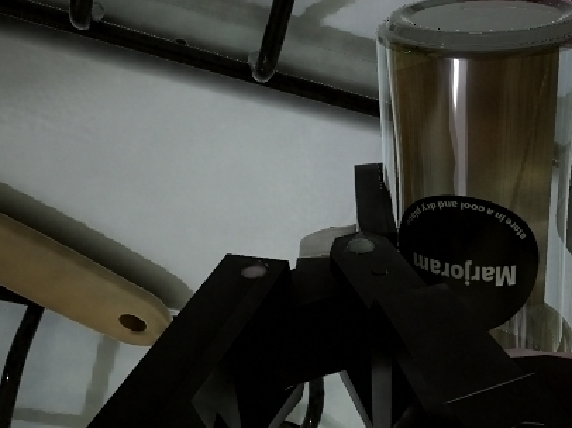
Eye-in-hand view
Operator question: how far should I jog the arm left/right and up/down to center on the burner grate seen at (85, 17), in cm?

The move is 10.6 centimeters to the left and 3.1 centimeters up.

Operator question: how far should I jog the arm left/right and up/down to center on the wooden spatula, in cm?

The move is 12.3 centimeters to the left and 7.3 centimeters down.

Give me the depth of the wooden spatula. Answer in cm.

About 26.8 centimeters from the camera.

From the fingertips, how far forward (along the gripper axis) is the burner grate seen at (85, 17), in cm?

Roughly 6.5 centimeters.

